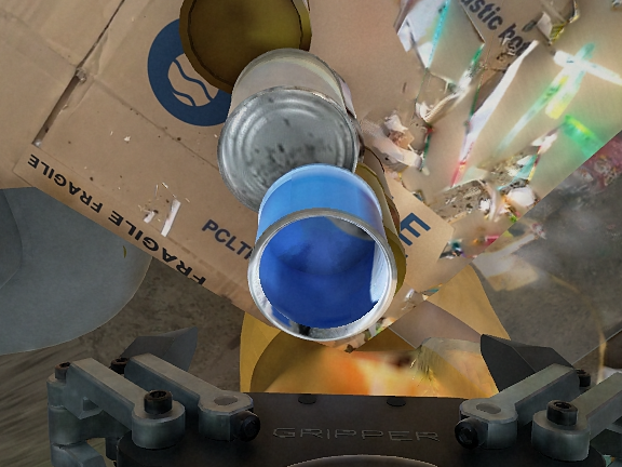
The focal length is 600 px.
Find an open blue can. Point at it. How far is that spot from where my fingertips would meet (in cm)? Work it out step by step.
Where the fingertips would meet: pixel (336, 326), depth ≈ 23.2 cm
Open blue can: pixel (310, 289), depth ≈ 33.0 cm
Ahead = object depth - fingertip depth = 33.0 - 23.2 = 9.8 cm
Right of the fingertips ≈ -0.8 cm
Down from the fingertips ≈ -0.5 cm
Total distance = √(ahead² + right² + down²) = √(9.8² + (-0.8)² + (-0.5)²) = 9.8 cm
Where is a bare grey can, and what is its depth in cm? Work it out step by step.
Location: (274, 127)
Opposite edges: (217, 151), (343, 99)
Apparent size = √((343 - 217)² + (151 - 99)²) = 136 px
Physical size ≈ 7.5 cm
Depth = focal length × physical size / apparent size = 600 × 7.5 / 136 = 33.1 cm
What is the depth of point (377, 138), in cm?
53.2
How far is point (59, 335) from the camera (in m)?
0.88
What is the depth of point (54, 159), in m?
0.54
